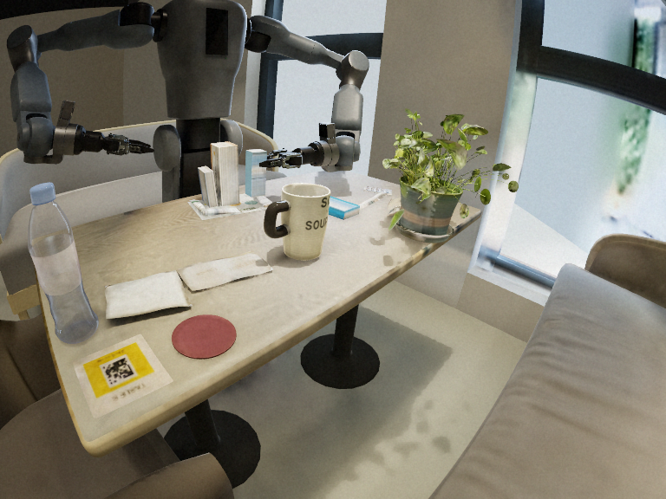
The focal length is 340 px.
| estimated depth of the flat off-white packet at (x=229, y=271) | 22.2 in |
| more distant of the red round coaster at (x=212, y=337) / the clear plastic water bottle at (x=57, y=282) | the red round coaster |
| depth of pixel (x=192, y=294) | 19.7 in |
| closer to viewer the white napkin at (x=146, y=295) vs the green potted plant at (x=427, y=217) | the white napkin |
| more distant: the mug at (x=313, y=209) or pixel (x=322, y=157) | pixel (x=322, y=157) |
